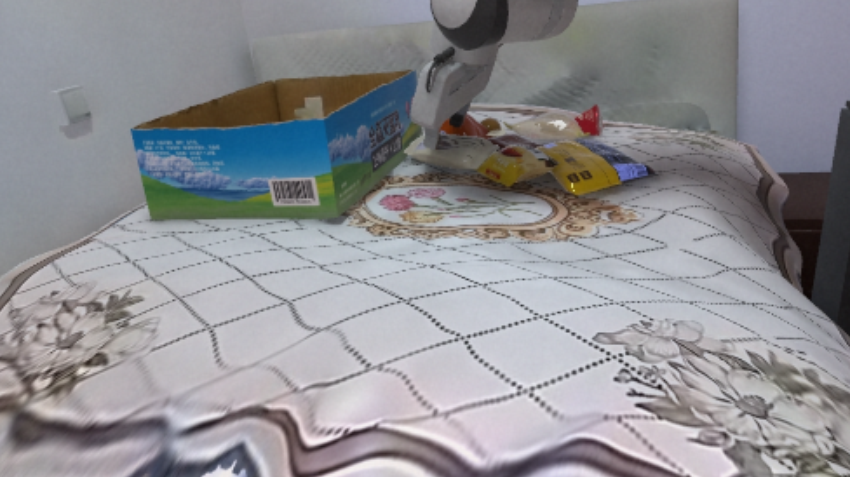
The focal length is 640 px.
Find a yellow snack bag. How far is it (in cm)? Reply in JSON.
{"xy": [519, 159], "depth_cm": 81.5}
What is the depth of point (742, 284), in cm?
56.9
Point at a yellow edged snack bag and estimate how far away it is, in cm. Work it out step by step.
Pixel: (556, 120)
Edges: (505, 126), (580, 126)
Size in pixels = 580 − 505 = 75 px
Actual size ≈ 11.0 cm
Depth = focal length × actual size / size in pixels = 640 × 11.0 / 75 = 93.9 cm
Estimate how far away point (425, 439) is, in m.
0.41
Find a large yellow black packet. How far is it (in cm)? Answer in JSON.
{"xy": [584, 157], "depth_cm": 82.6}
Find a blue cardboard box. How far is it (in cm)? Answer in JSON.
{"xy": [295, 150], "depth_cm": 69.0}
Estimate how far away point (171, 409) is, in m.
0.47
